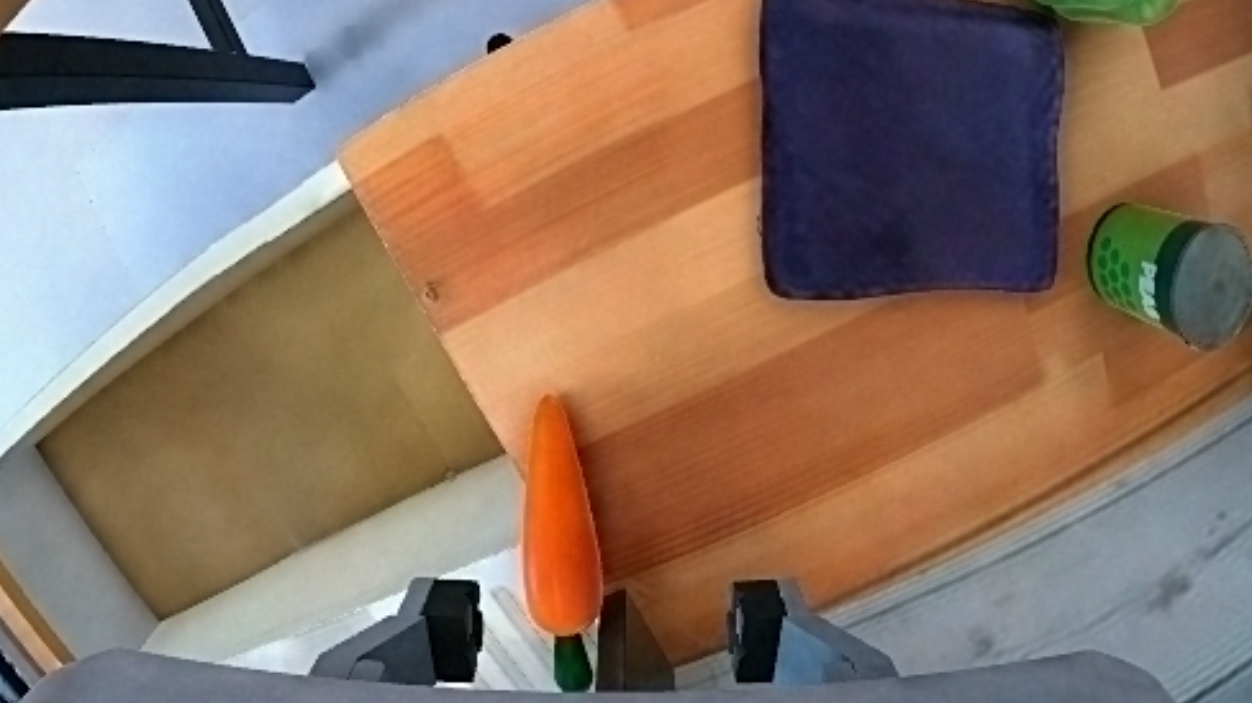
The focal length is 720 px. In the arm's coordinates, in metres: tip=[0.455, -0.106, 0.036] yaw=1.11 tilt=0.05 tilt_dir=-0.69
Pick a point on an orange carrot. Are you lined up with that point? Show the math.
Orange carrot: at (550, 583)
Where the gripper would land: (610, 425)
Offset right in the picture: about -0.022 m
Offset up in the picture: about -0.049 m
Picture right, in the arm's axes = (cos(yaw), sin(yaw)) = (cos(1.11), sin(1.11)) = (0.445, 0.896)
Picture up, in the arm's axes = (-sin(yaw), cos(yaw)) = (-0.896, 0.445)
Move = offset right * picture right + offset up * picture up = -0.022 * (0.445, 0.896) + (-0.049) * (-0.896, 0.445) = (0.034, -0.042) m
New position = tip + move = (0.455, -0.106) + (0.034, -0.042) = (0.489, -0.148) m
Length of the move = sqrt(0.034^2 + (-0.042)^2) = 0.054 m
Lined up (within 0.02 m)? 0.054 >= 0.02, so no
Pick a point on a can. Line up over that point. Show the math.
Can: at (1135, 250)
Where the gripper would land: (610, 425)
Offset right in the picture: about 0.181 m
Offset up in the picture: about 0.076 m
Picture right, in the arm's axes = (cos(yaw), sin(yaw)) = (cos(1.11), sin(1.11)) = (0.445, 0.896)
Picture up, in the arm's axes = (-sin(yaw), cos(yaw)) = (-0.896, 0.445)
Move = offset right * picture right + offset up * picture up = 0.181 * (0.445, 0.896) + 0.076 * (-0.896, 0.445) = (0.012, 0.196) m
New position = tip + move = (0.455, -0.106) + (0.012, 0.196) = (0.467, 0.090) m
Length of the move = sqrt(0.012^2 + 0.196^2) = 0.196 m
Lined up to begin with (within 0.02 m)? 0.196 >= 0.02, so no
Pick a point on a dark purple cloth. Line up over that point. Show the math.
Dark purple cloth: at (922, 201)
Where the gripper would land: (610, 425)
Offset right in the picture: about 0.103 m
Offset up in the picture: about 0.082 m
Picture right, in the arm's axes = (cos(yaw), sin(yaw)) = (cos(1.11), sin(1.11)) = (0.445, 0.896)
Picture up, in the arm's axes = (-sin(yaw), cos(yaw)) = (-0.896, 0.445)
Move = offset right * picture right + offset up * picture up = 0.103 * (0.445, 0.896) + 0.082 * (-0.896, 0.445) = (-0.028, 0.129) m
New position = tip + move = (0.455, -0.106) + (-0.028, 0.129) = (0.427, 0.023) m
Length of the move = sqrt((-0.028)^2 + 0.129^2) = 0.132 m
Lined up to begin with (within 0.02 m)? 0.132 >= 0.02, so no
